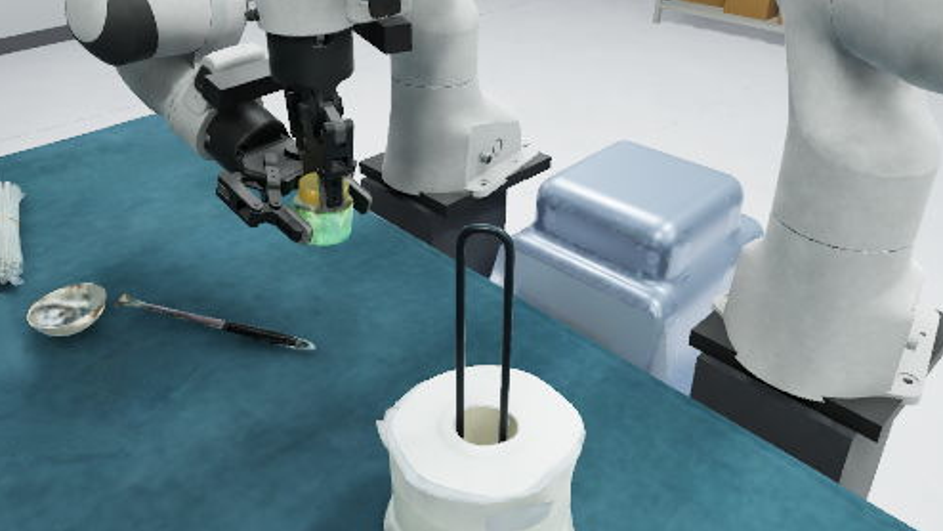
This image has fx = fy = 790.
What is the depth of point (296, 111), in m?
0.728
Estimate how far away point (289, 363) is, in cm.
73.3
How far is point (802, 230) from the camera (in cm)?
64.1
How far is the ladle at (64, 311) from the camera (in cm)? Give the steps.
True span: about 7.4 cm
Endpoints: (30, 323), (106, 297)
Apparent span = sqrt((106 - 30)^2 + (323 - 297)^2) = 80 px
Distance from the camera = focal length * true span / apparent span = 790 * 7.4 / 80 = 73.1 cm
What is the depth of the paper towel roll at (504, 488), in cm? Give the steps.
True span: about 11.6 cm
Endpoints: (391, 488), (570, 488)
Apparent span = 570 - 391 = 179 px
Distance from the camera = focal length * true span / apparent span = 790 * 11.6 / 179 = 51.2 cm
